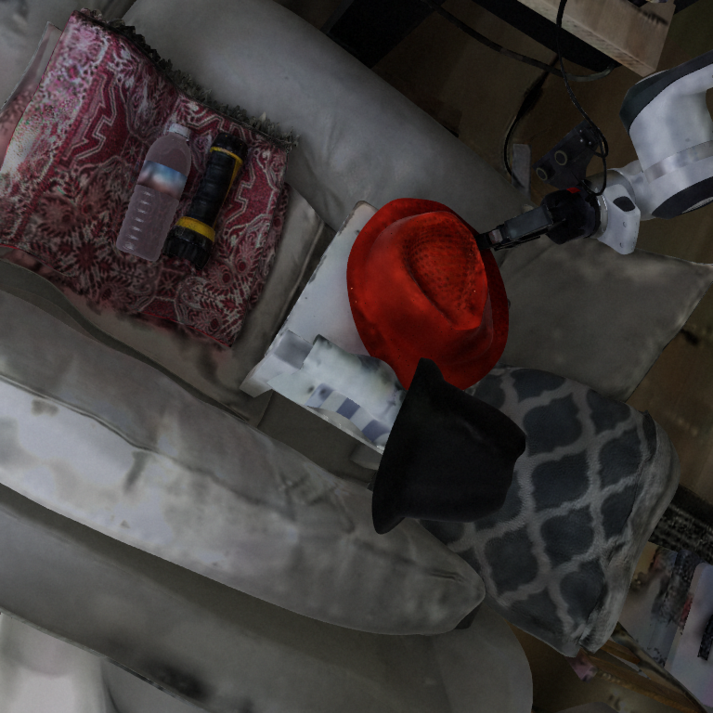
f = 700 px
Q: In this picture, how far from the camera is the checked towel at <332, 373>?
A: That's 26.8 inches.
Q: Where along the depth axis is the black hat at <460, 448>, counting from the camera?
A: 27.4 inches.
Q: Need depth of the clear plastic bottle at <169, 168> from the camera.
A: 38.8 inches.
Q: Which is closer to the camera if you compare the point at <563, 538> and the sofa back cushion at <135, 462>?
A: The sofa back cushion at <135, 462> sits closer.
Q: Work out how far the point at <215, 133> is from the camera's viewpoint.
A: That's 41.4 inches.
Q: The point at <4, 572> is it farther from camera than the point at <408, 24>? Reply YES or NO.
A: NO.
Q: From this vantage point, how far off is the point at <382, 574>?
A: It's roughly 34.7 inches from the lens.
